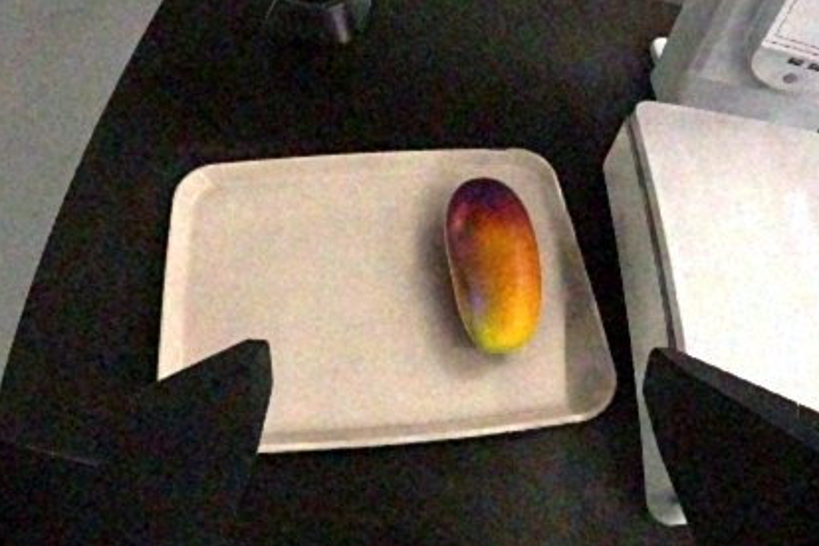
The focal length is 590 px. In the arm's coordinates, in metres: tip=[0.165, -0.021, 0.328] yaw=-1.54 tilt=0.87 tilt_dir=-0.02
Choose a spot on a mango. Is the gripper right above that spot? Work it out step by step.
Mango: at (510, 304)
Going straight down, the gripper lands at: (400, 515)
Error right in the image ≈ 0.062 m
Error up in the image ≈ 0.125 m
Image right, in the arm's axes = (cos(yaw), sin(yaw)) = (cos(-1.54), sin(-1.54)) = (0.031, -1.000)
Image up, in the arm's axes = (-sin(yaw), cos(yaw)) = (1.000, 0.031)
Move = error right × image right + error up × image up = 0.062 × (0.031, -1.000) + 0.125 × (1.000, 0.031) = (0.127, -0.058) m
New position = tip + move = (0.165, -0.021) + (0.127, -0.058) = (0.292, -0.079) m
Length of the move = √(0.127² + (-0.058)²) = 0.140 m
Lined up (within 0.02 m)? 0.140 ≥ 0.02, so no
